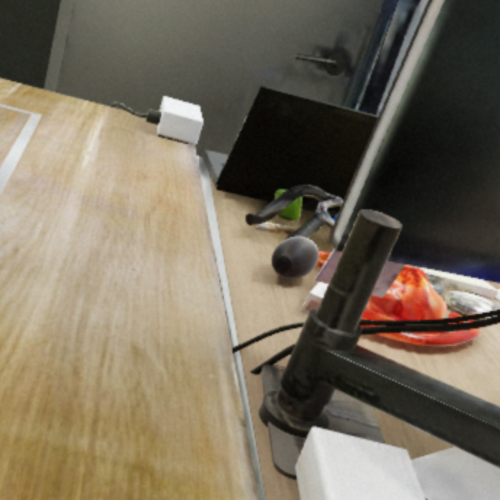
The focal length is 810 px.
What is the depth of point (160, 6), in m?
2.56
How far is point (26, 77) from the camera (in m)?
2.63
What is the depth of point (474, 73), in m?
0.66
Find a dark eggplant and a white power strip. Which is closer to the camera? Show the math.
Dark eggplant: pixel (298, 265), depth ~ 102.4 cm
White power strip: pixel (186, 128), depth ~ 141.1 cm
Compare the depths: 102.4 < 141.1
Closer to the camera: dark eggplant
